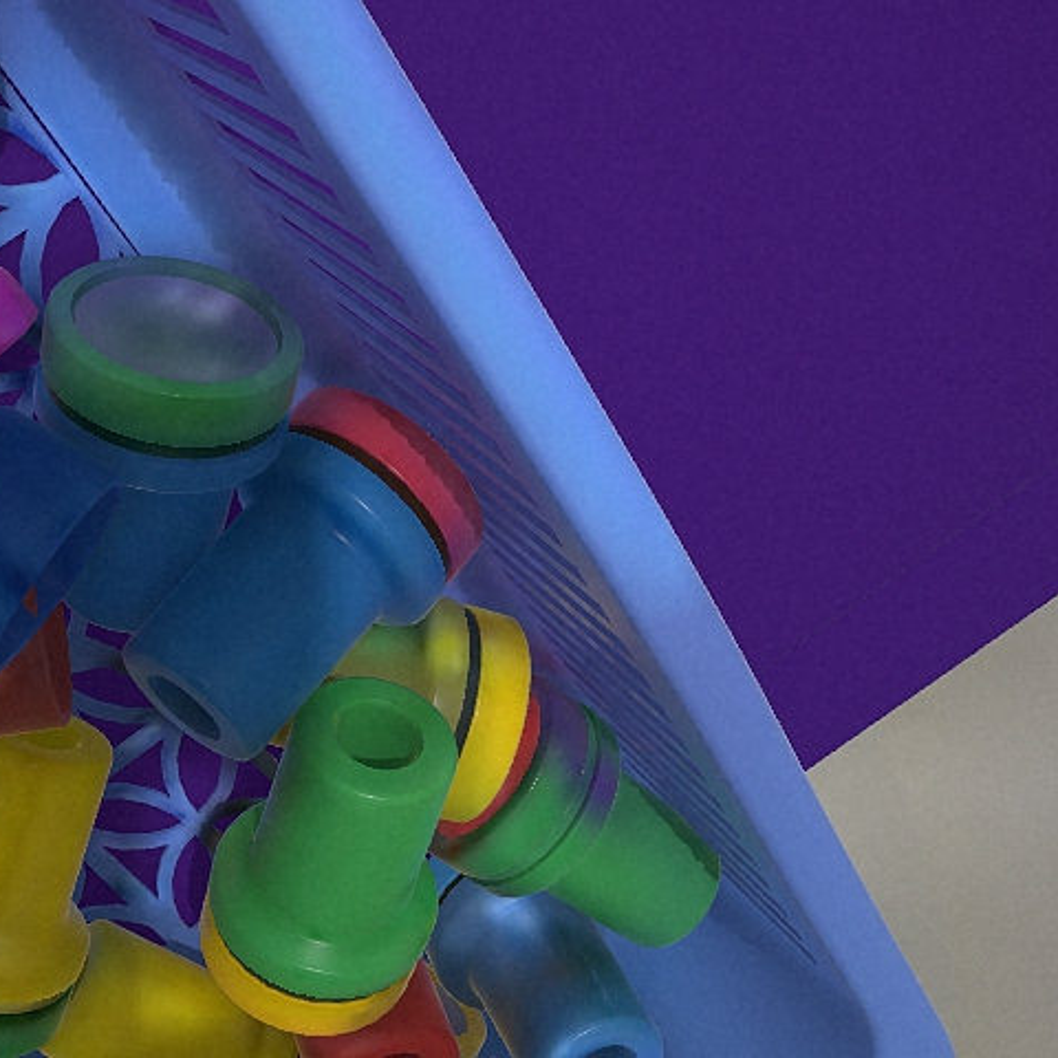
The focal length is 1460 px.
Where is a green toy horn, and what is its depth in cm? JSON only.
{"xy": [285, 944], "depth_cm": 13.6}
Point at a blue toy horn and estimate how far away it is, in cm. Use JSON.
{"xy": [362, 501], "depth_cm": 12.7}
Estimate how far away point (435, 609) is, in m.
0.15
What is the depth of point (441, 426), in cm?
13.0
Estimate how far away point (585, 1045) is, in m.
0.15
